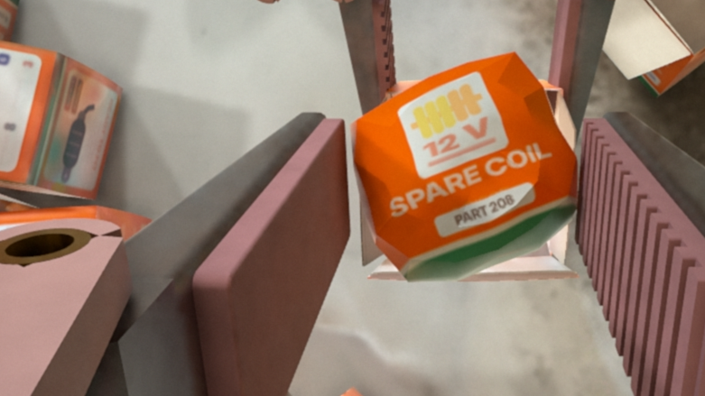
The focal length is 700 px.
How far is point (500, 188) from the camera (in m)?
0.100
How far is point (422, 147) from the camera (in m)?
0.100
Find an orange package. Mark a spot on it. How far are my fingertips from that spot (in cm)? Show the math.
Where the fingertips would meet: at (462, 179), depth ≈ 10.8 cm
Orange package: at (467, 129), depth ≈ 9.9 cm
Forward = object depth - fingertip depth = 9.9 - 10.8 = -0.9 cm
Right of the fingertips ≈ 0.0 cm
Down from the fingertips ≈ -0.6 cm
Total distance = √(forward² + right² + down²) = √((-0.9)² + 0.0² + (-0.6)²) = 1.1 cm
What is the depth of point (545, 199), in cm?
10.0
